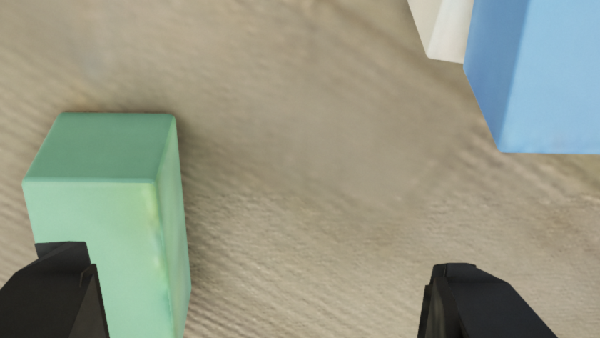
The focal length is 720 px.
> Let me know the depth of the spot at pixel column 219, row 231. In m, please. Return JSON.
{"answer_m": 0.195}
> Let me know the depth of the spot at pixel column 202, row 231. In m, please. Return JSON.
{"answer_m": 0.195}
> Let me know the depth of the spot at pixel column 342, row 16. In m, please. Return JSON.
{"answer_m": 0.161}
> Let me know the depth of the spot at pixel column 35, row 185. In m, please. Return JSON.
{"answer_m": 0.150}
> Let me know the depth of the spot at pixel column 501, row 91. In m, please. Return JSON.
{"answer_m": 0.110}
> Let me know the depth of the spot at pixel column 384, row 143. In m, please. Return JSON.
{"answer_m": 0.180}
